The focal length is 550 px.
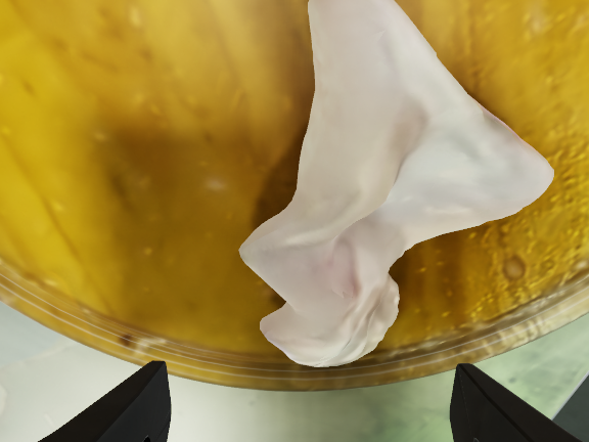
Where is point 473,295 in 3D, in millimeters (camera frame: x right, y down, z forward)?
(57, 23, 174)

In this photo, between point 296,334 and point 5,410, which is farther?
point 5,410

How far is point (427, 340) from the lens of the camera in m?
0.181

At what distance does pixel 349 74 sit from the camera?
0.384 ft

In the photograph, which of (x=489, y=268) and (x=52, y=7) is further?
(x=489, y=268)

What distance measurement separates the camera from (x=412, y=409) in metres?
0.224

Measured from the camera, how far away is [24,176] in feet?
0.513

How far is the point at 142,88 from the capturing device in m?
0.146

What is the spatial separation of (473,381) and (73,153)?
0.119m

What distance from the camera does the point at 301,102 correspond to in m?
0.147

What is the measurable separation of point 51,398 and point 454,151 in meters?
0.186

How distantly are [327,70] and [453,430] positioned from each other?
0.081 metres

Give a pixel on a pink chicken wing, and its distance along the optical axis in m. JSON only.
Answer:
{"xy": [412, 149], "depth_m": 0.127}

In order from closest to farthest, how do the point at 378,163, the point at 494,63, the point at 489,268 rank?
the point at 378,163
the point at 494,63
the point at 489,268

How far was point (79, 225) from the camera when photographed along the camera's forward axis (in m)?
0.163

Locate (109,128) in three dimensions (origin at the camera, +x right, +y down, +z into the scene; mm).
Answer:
(-50, -25, 150)

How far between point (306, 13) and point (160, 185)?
0.062 meters

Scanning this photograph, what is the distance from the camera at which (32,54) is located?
0.466 ft
